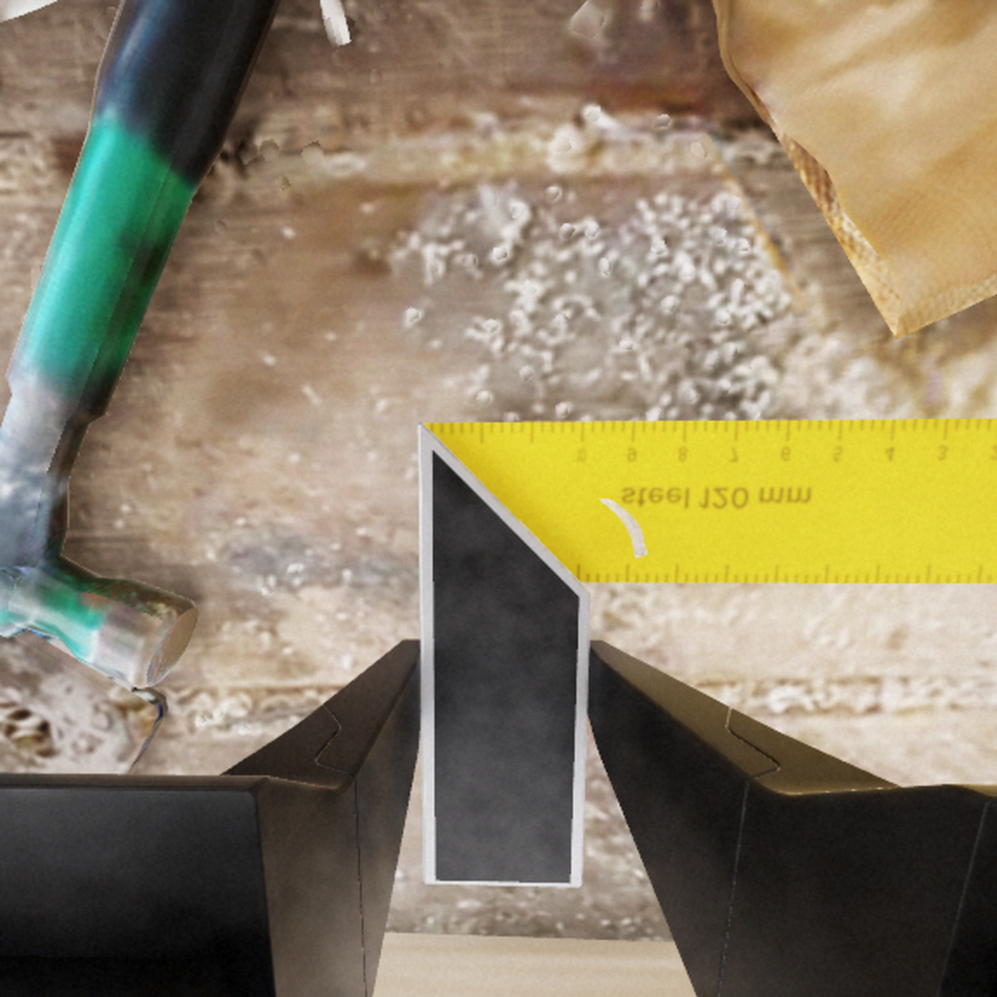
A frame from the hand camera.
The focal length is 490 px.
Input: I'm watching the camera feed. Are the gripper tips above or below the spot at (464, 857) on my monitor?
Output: above
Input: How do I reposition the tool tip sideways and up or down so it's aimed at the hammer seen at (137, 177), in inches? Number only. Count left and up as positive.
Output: [+3.1, +4.1]
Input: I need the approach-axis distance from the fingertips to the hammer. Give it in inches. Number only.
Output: 0.8
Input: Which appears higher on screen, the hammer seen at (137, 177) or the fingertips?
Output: the hammer seen at (137, 177)
